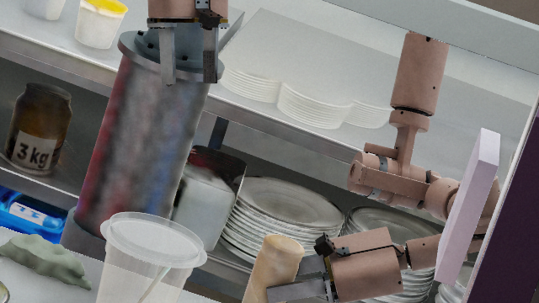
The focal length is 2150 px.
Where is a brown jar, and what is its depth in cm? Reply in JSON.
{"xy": [33, 140], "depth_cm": 456.2}
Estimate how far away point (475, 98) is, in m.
5.04
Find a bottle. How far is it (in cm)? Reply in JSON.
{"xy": [281, 269], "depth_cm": 313.0}
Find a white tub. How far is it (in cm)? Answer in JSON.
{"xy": [103, 13], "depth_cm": 443.6}
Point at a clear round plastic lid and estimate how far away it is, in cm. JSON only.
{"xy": [157, 244], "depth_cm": 306.3}
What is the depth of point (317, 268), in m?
3.21
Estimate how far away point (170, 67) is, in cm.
323.8
